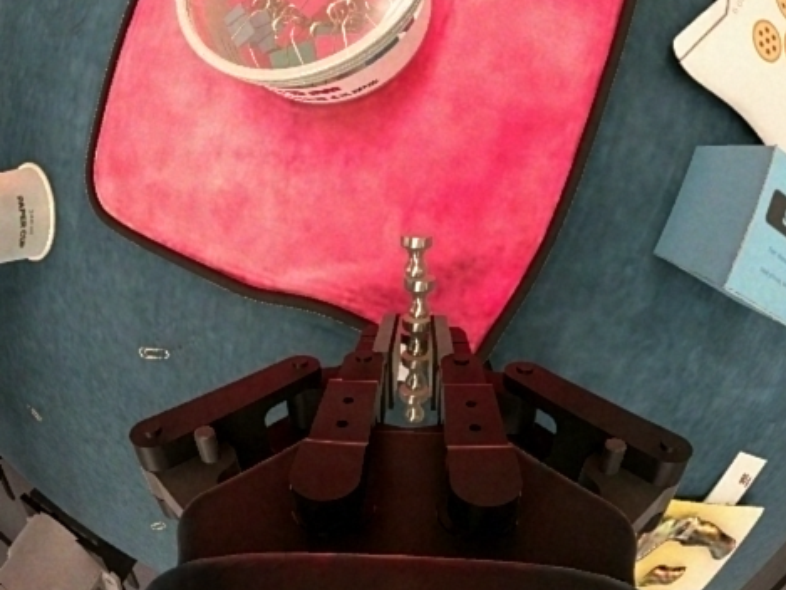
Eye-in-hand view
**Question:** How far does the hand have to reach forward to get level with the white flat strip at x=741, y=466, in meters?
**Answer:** Roughly 0.054 meters.

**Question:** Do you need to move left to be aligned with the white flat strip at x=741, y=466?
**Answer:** No.

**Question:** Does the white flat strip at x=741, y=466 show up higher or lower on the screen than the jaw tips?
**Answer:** Lower.

